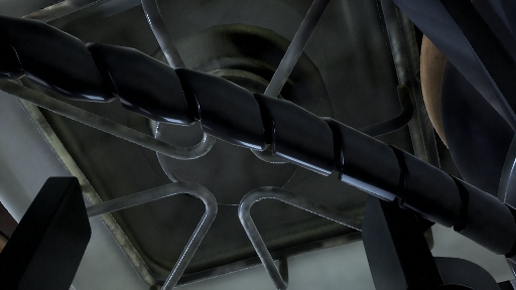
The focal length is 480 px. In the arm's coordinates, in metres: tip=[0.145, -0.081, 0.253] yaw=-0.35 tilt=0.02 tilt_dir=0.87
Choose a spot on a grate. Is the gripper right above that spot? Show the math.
Grate: at (33, 98)
Where the gripper would land: (240, 13)
Gap right in the image ≈ -0.103 m
Gap up in the image ≈ -0.025 m
Image right, in the arm's axes = (cos(yaw), sin(yaw)) = (cos(-0.35), sin(-0.35)) = (0.939, -0.343)
Image up, in the arm's axes = (-sin(yaw), cos(yaw)) = (0.343, 0.939)
Move = gap right * image right + gap up * image up = -0.103 * (0.939, -0.343) + (-0.025) * (0.343, 0.939) = (-0.105, 0.012) m
New position = tip + move = (0.145, -0.081) + (-0.105, 0.012) = (0.040, -0.069) m
Distance to move = sqrt((-0.105)^2 + 0.012^2) = 0.106 m
Lined up (within 0.02 m)? 0.106 >= 0.02, so no
